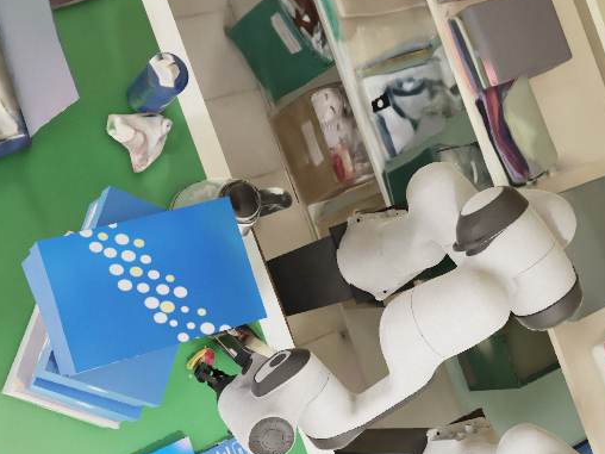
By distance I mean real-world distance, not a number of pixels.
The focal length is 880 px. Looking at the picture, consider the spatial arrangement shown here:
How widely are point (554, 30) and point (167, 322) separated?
4.838 ft

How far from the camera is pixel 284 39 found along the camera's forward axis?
2.812 meters

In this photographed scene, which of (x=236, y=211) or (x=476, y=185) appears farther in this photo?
(x=476, y=185)

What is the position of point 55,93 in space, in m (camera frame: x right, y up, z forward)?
(-0.418, 0.225, 1.498)

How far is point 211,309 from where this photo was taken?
1.292m

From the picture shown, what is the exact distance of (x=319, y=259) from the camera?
188.7 cm

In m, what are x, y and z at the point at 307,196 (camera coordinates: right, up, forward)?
(0.018, 0.103, 2.958)

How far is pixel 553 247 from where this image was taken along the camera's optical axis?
122.0cm

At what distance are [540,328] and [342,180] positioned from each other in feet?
5.352

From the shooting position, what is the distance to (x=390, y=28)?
2.715 meters

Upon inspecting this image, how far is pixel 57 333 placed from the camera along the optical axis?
3.977 feet

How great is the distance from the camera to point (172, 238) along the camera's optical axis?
1285mm

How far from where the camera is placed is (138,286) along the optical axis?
4.085 ft

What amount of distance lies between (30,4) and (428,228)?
2.551ft

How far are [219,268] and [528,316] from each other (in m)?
0.448

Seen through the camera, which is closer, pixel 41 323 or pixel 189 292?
pixel 189 292

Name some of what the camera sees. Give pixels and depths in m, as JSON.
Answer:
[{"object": "blue shoebox", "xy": [92, 324], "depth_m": 1.204}]

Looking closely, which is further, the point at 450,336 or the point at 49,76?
the point at 49,76
